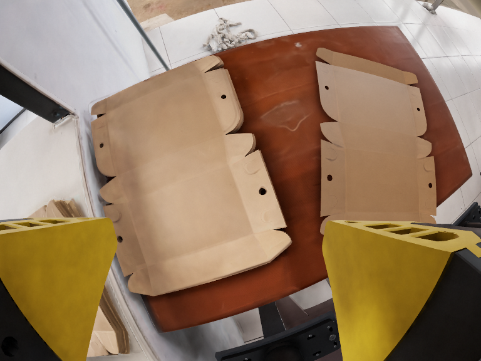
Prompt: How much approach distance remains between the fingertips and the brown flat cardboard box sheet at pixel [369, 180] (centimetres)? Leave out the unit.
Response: 25.0

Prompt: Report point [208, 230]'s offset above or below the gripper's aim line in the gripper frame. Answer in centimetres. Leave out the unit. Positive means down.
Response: +12.6

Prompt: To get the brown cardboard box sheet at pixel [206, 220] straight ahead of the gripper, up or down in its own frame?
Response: down

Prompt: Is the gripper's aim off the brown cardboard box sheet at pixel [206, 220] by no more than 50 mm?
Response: No

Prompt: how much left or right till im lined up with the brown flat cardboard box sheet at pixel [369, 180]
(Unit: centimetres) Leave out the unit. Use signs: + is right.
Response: +23.5

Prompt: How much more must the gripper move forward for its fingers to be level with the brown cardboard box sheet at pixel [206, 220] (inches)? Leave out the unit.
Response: 8.4

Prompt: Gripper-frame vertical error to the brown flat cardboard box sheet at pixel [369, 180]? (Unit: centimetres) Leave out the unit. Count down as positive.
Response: +6.1

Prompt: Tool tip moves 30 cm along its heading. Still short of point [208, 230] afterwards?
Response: No

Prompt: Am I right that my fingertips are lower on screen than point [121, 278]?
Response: No

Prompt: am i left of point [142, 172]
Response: No

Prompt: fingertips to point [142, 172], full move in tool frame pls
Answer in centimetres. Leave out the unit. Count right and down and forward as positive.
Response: -14.7, +4.6, +24.7

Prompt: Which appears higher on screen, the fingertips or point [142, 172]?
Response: Point [142, 172]

